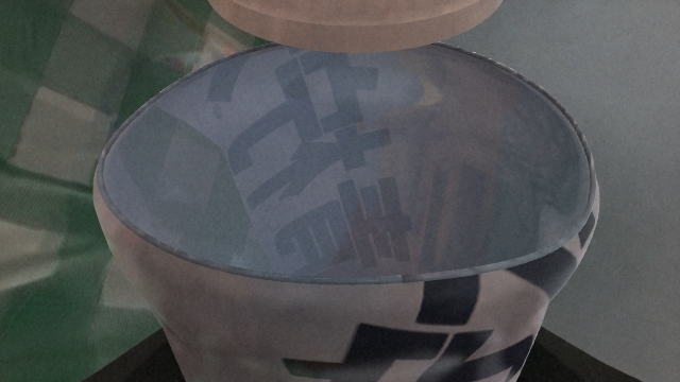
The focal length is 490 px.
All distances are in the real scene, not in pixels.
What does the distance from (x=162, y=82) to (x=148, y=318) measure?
4.43 inches

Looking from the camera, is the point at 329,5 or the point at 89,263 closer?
the point at 329,5

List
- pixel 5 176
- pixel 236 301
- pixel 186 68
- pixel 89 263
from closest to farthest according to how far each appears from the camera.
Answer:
pixel 236 301 → pixel 5 176 → pixel 89 263 → pixel 186 68

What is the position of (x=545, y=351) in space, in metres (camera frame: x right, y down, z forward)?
(0.037, 0.029, 0.087)

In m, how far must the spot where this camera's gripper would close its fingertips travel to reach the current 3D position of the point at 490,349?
0.064

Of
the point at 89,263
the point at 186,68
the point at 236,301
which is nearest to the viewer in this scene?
the point at 236,301

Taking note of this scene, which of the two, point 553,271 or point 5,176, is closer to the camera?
point 553,271

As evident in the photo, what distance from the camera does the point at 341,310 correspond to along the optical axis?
4.4 centimetres

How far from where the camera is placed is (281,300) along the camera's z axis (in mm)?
44

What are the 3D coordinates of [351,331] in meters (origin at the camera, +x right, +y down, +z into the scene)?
(0.001, 0.013, 0.045)

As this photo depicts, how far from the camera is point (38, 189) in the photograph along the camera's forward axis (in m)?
0.187

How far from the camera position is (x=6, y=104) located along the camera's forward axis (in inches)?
7.36

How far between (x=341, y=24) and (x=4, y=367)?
7.58 inches

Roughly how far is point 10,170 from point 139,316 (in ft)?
0.264

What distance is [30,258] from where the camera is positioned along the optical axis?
186 millimetres

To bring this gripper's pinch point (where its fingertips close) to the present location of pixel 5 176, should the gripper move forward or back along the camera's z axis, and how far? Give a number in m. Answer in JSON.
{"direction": "forward", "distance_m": 0.064}

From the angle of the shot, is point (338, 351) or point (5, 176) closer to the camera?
point (338, 351)

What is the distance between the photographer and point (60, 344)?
191 millimetres

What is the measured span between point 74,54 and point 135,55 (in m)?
0.028

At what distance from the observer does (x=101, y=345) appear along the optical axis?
202 mm

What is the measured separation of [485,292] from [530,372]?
58 mm

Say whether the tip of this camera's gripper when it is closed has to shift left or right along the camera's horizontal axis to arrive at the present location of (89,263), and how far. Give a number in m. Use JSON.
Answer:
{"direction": "left", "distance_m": 0.104}

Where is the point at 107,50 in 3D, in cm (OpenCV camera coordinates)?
(-10.4, -6.3, 21.8)

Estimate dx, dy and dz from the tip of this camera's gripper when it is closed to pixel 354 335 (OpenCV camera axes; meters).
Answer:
(0.000, -0.020, -0.071)

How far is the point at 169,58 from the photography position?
0.242 metres

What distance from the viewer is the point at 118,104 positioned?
0.220m
